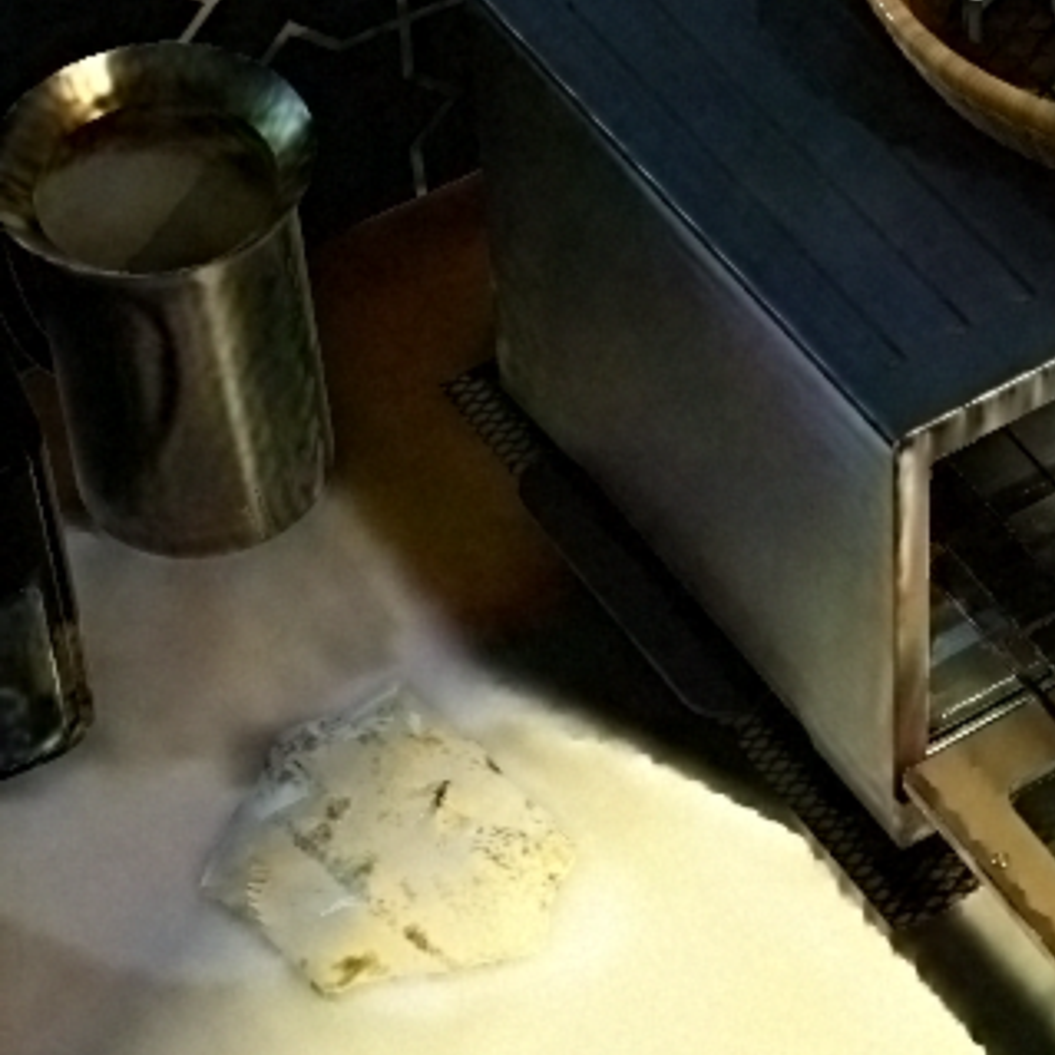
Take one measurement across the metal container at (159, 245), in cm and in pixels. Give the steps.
Real size ≈ 21.6 cm
Edge pixels: (149, 43), (176, 558)
Size in the image = √((176 - 149)² + (558 - 43)²) = 516 px
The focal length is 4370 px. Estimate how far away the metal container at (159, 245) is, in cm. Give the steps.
Distance from the camera = focal length · real size / size in the image = 4370 · 21.6 / 516 = 182.9 cm
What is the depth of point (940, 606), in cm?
172.1
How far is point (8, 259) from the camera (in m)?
1.820
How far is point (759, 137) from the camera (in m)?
1.642
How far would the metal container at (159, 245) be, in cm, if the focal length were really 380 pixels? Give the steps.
Distance from the camera = focal length · real size / size in the image = 380 · 21.6 / 516 = 15.9 cm
